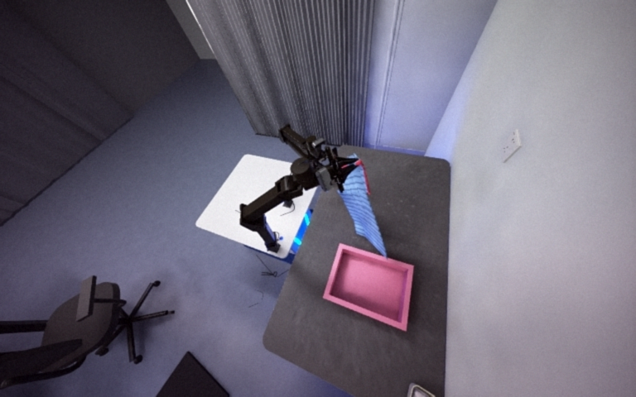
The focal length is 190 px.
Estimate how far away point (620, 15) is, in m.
0.416
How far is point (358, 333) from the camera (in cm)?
86.4
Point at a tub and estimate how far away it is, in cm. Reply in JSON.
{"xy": [380, 285], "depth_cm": 94.7}
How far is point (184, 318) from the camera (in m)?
1.699
